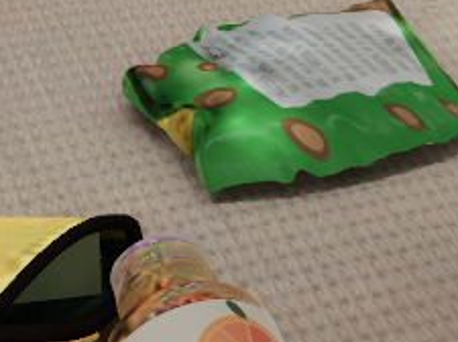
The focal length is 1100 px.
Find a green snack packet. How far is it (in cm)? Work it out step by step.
Location: (312, 82)
Opposite edges: (152, 120), (443, 69)
Span in pixels = √((443 − 152)² + (120 − 69)²) = 295 px
Physical span ≈ 15.7 cm
Distance from the camera = focal length × physical span / span in pixels = 1100 × 15.7 / 295 = 58.5 cm
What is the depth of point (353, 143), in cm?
53.8
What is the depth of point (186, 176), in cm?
53.7
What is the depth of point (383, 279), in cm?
50.3
